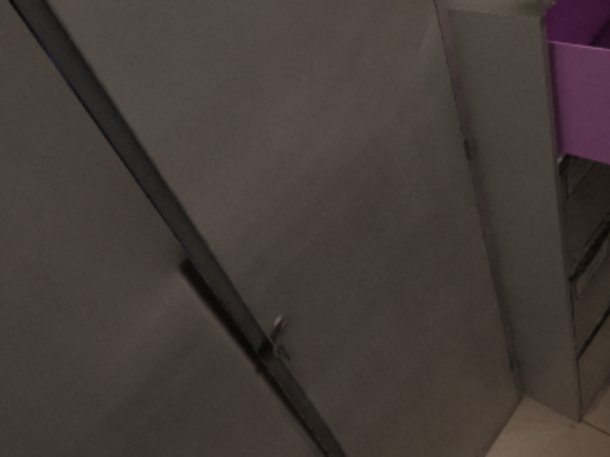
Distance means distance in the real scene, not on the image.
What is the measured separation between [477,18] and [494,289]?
718mm

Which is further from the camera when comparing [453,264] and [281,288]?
[453,264]

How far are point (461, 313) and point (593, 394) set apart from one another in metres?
0.654

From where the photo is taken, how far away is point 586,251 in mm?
1395

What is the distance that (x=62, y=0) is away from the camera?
605 mm

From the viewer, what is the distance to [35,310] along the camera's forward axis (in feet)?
2.260

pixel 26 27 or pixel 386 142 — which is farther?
pixel 386 142

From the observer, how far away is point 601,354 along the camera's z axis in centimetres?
172.4

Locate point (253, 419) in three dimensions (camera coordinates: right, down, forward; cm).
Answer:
(-8.2, 30.4, 101.7)

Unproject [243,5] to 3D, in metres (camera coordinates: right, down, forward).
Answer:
(-0.072, -0.263, 0.754)

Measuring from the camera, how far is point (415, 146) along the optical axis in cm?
109.6

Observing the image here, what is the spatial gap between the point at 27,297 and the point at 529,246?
102.4 centimetres

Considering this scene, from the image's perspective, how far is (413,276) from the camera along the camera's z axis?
123.1 centimetres

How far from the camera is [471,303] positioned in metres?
1.448

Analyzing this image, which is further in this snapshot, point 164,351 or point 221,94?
point 164,351

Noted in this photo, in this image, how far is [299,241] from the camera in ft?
3.153

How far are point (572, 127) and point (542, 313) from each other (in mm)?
573

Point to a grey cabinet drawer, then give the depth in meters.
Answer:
[588,360], 1.659 meters
